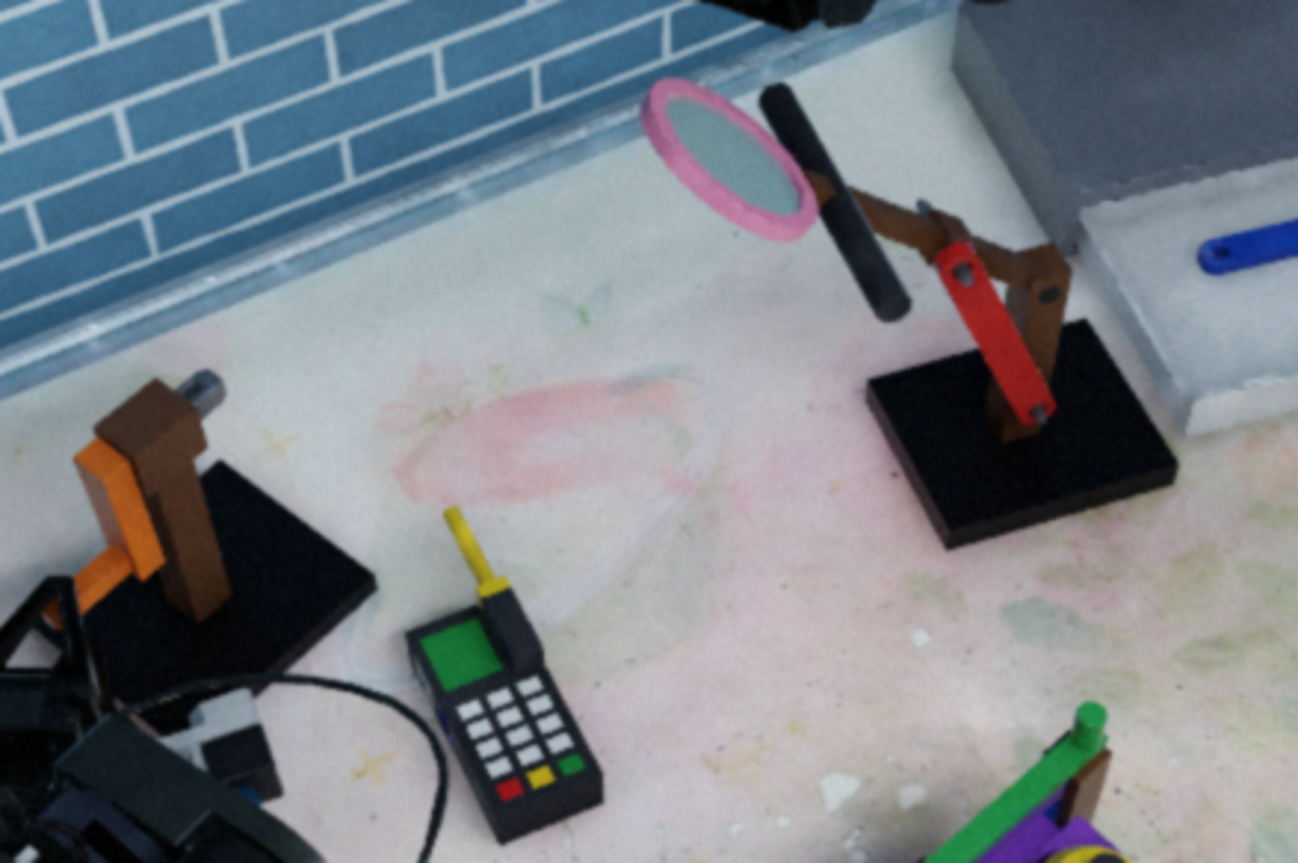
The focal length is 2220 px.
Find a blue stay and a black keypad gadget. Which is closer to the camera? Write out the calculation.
Blue stay: pixel (1272, 246), depth: about 124.3 cm
Black keypad gadget: pixel (483, 728), depth: about 107.8 cm
Compare the depths: 107.8 < 124.3
Answer: black keypad gadget
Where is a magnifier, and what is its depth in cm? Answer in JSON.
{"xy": [929, 406], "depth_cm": 119.4}
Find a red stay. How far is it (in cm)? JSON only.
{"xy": [1003, 341], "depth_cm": 108.9}
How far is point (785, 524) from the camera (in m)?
1.176
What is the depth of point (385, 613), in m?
1.158
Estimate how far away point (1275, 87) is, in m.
1.272
